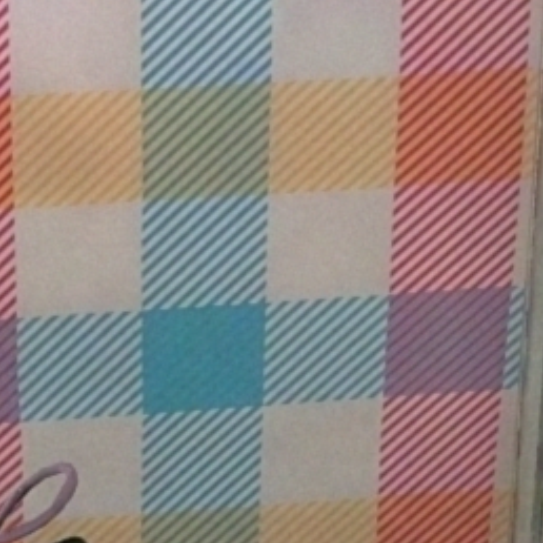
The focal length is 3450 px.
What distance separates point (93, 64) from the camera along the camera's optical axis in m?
2.31

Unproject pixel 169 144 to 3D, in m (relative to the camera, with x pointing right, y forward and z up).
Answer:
(-0.069, 2.346, 0.086)

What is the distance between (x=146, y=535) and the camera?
251.3cm

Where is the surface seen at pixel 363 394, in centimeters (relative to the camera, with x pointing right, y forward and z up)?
(6.6, 247.7, -8.8)

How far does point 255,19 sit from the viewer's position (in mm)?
2307

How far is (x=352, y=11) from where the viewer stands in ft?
7.59

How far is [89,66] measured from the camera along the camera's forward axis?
2306 millimetres

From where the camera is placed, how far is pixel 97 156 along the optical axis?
2342mm

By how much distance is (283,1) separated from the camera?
90.65 inches

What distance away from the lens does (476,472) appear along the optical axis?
2528 millimetres

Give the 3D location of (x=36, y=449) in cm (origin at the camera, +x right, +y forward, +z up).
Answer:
(-16.7, 245.9, -12.7)

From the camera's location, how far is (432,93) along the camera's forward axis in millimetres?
2357
